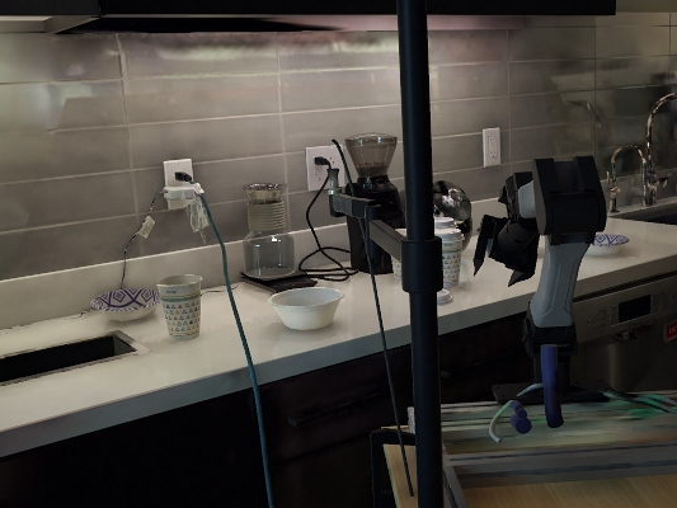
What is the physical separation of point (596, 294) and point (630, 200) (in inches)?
42.40

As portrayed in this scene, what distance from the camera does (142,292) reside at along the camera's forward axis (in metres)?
1.822

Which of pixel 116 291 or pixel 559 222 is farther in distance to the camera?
pixel 116 291

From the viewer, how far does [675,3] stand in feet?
9.426

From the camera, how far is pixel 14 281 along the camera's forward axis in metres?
1.721

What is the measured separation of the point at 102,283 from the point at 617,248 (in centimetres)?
127.6

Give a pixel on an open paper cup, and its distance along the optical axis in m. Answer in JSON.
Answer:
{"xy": [188, 297], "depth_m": 1.541}

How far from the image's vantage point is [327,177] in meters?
2.036

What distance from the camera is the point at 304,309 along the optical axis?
154.7cm

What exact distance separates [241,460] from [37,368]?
0.458 meters

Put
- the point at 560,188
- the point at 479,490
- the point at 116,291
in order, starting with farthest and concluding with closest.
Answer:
the point at 116,291 → the point at 560,188 → the point at 479,490

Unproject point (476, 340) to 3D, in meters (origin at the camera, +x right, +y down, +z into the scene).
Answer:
(0.290, 0.182, 1.691)

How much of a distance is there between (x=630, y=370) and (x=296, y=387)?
0.946 metres

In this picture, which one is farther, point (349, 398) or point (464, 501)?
point (349, 398)

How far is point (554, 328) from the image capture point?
1366 millimetres

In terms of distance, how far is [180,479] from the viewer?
1.353 metres

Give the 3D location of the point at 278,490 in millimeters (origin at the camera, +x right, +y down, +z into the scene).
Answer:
(-108, 429, 1464)

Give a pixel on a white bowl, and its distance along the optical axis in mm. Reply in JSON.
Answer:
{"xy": [299, 315], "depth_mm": 1557}

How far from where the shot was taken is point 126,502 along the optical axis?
1.303 metres

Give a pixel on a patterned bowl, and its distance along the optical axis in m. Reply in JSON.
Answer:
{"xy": [122, 301], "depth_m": 1.816}

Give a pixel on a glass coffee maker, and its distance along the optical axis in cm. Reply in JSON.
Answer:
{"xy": [274, 257], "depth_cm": 192.0}
